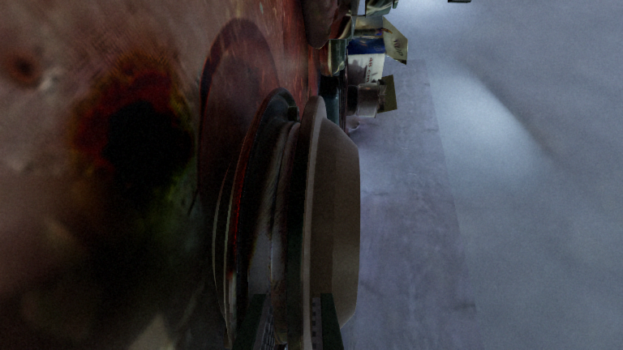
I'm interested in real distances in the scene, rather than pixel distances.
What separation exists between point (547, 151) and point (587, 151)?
4.48 inches

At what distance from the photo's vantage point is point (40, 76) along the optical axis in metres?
0.059

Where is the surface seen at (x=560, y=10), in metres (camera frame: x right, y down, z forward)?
(1.123, -0.739, 1.155)

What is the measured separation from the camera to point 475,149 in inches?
32.94

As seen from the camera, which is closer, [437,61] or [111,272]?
[111,272]

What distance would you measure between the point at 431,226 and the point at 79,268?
77.9cm

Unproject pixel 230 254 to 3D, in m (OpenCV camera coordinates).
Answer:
(-0.030, 0.030, 0.096)

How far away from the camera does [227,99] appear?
153mm

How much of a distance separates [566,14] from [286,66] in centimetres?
154.5

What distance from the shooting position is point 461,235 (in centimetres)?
70.5

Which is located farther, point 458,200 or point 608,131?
point 608,131

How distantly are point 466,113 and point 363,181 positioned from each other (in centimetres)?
47.0

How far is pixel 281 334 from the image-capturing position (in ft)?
0.438

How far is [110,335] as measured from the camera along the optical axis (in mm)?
79

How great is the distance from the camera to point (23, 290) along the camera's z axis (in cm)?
5.6

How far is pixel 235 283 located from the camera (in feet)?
0.317

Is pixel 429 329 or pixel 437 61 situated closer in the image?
pixel 429 329
